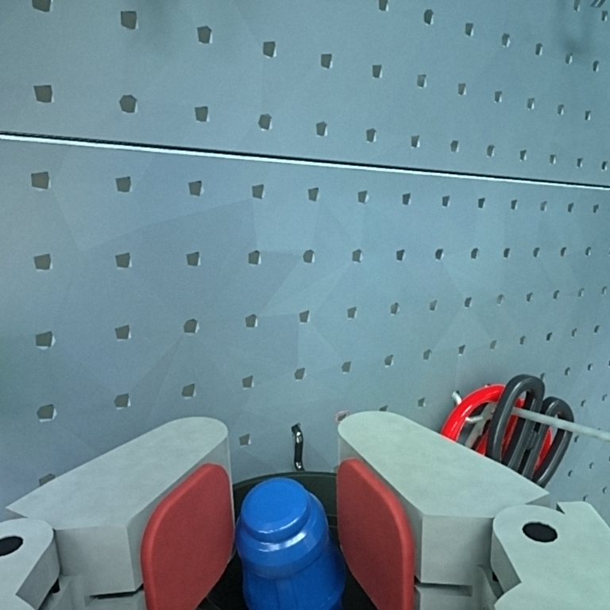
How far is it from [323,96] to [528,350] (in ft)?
0.642

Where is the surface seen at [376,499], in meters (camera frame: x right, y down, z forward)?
(0.015, 0.041, 0.126)

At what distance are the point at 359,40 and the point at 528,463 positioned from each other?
223mm

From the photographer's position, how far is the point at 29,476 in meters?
0.196

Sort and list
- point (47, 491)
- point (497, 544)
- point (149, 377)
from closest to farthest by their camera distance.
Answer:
point (497, 544), point (47, 491), point (149, 377)

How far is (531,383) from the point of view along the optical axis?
29.6cm

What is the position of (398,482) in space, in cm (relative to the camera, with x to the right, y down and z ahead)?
(2.0, 3.7, 12.5)

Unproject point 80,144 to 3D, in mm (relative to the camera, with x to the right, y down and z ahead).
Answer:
(-69, -49, 182)

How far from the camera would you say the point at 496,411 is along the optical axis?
0.294m

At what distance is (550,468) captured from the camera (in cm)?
32.0

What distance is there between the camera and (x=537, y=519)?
109mm

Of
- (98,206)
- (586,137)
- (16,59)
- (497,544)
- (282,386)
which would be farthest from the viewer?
(586,137)

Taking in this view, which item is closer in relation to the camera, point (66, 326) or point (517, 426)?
point (66, 326)

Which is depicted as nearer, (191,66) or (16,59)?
(16,59)

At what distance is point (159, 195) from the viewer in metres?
0.200

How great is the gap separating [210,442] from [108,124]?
0.106 metres

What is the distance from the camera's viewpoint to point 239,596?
213 millimetres

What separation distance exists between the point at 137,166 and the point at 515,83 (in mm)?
190

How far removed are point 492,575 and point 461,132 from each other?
0.209m

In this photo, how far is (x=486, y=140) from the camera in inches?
11.09

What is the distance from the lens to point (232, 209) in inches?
8.51

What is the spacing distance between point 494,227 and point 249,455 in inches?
6.49
